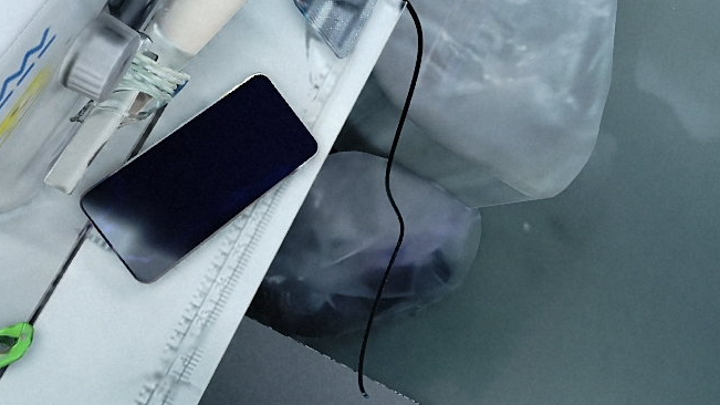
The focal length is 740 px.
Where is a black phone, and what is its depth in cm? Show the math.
Position in the image: (225, 145)
Edge pixels: (108, 245), (291, 105)
Size in the image = √((291 - 108)² + (245 - 105)²) = 230 px
Physical size ≈ 15.8 cm
Distance = focal length × physical size / size in the image = 740 × 15.8 / 230 = 50.8 cm
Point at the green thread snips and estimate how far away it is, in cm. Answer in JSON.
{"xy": [16, 353], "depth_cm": 47.1}
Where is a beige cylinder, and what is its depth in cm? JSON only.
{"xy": [190, 14], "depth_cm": 45.1}
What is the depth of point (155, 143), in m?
0.513
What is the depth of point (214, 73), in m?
0.543
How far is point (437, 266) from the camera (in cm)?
125.5
